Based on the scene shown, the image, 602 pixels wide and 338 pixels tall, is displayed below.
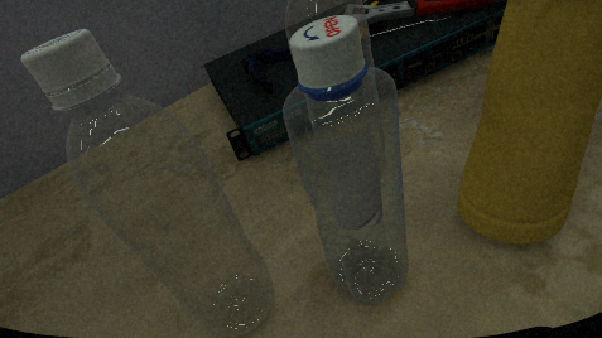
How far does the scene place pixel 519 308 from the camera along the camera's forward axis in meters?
0.217

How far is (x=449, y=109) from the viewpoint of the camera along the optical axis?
0.388 metres

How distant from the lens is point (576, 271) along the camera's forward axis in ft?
0.745

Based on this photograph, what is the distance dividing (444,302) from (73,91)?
24.5 centimetres

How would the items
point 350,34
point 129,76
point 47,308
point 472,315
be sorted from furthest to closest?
point 129,76 → point 47,308 → point 472,315 → point 350,34

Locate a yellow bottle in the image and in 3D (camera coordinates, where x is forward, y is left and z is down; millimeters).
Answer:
(568,19), at (158, -115, -65)

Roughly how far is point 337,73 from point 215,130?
377mm

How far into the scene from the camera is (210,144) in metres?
0.459

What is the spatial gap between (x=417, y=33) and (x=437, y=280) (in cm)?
33.9

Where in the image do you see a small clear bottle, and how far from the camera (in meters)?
(335, 169), 0.161 meters

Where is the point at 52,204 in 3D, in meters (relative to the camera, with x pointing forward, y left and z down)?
(0.440, 0.367, 0.053)

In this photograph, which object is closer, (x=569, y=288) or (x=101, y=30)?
(x=569, y=288)

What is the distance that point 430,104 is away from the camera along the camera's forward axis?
40.4 centimetres

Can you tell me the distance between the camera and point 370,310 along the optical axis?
0.764 feet

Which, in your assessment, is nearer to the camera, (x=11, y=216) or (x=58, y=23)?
(x=11, y=216)

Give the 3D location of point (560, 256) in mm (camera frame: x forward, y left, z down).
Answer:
(236, -169, 58)

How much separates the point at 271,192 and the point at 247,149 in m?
0.080

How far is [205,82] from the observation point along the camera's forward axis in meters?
0.661

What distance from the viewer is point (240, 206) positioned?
1.132 feet
